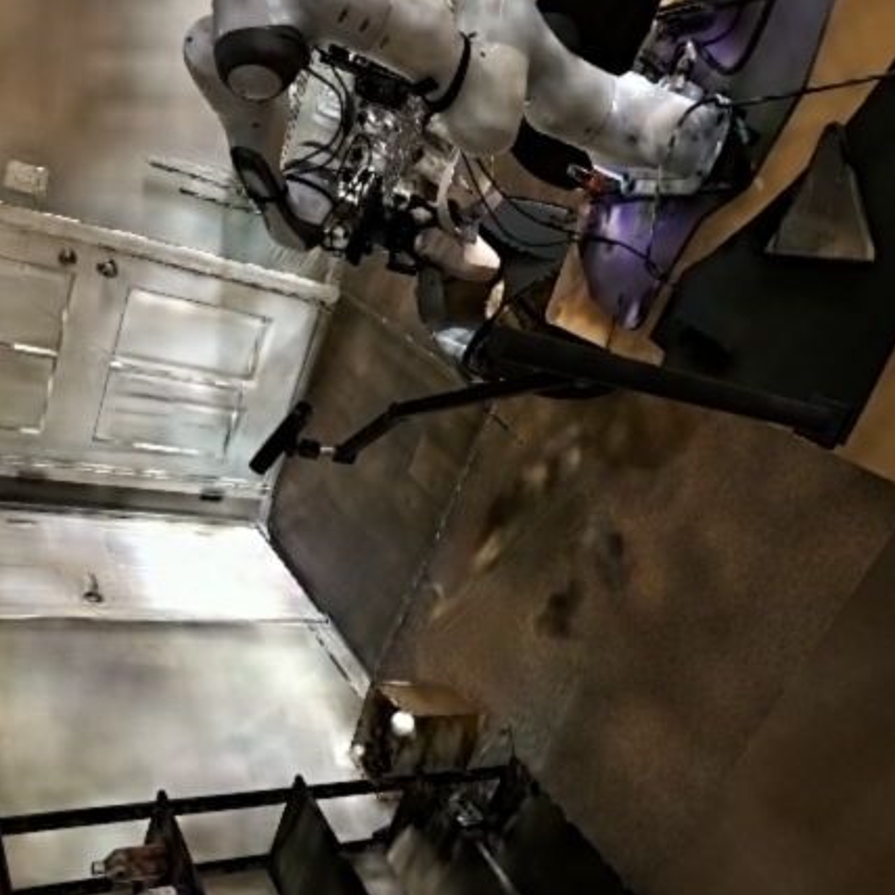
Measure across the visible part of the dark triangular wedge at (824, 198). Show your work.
Actual size ≈ 18.2 cm
Edges: (819, 258), (831, 123)
Size in the image = √((831 - 819)² + (258 - 123)²) = 136 px
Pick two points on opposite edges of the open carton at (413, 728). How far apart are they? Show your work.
Actual size ≈ 41.1 cm
Edges: (355, 731), (483, 725)
Size in the image = √((483 - 355)² + (731 - 725)²) = 128 px
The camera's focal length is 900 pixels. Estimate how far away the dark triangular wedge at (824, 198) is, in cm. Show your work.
Depth = focal length × actual size / size in the image = 900 × 18.2 / 136 = 120.4 cm
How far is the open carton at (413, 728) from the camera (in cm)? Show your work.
Depth = focal length × actual size / size in the image = 900 × 41.1 / 128 = 289.0 cm
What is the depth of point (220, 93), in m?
1.24
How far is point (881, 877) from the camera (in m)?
1.82
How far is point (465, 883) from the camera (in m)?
2.26
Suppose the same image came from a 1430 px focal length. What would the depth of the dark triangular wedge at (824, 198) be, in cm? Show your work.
Depth = focal length × actual size / size in the image = 1430 × 18.2 / 136 = 191.4 cm
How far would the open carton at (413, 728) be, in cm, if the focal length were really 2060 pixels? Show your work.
Depth = focal length × actual size / size in the image = 2060 × 41.1 / 128 = 661.5 cm
